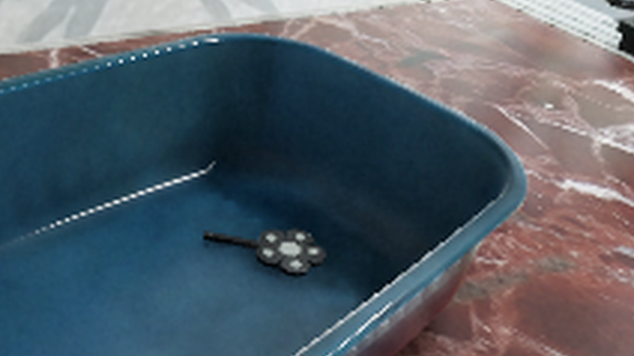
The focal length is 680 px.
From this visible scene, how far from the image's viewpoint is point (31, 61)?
0.414 meters

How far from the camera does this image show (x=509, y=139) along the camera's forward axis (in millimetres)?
446

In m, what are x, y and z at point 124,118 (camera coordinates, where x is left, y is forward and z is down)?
(0.082, 0.291, -0.025)

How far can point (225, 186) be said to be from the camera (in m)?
0.334

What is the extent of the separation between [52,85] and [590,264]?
0.262m

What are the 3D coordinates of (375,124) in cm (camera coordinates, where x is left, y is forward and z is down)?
(-2.7, 31.9, -2.4)

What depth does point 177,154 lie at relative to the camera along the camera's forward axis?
32.6 centimetres

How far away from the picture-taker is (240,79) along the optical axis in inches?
13.11

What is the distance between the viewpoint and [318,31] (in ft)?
1.796

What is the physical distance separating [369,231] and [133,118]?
120 millimetres

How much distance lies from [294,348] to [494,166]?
0.354 ft

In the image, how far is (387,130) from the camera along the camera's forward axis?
1.036ft

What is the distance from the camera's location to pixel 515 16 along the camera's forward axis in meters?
0.682
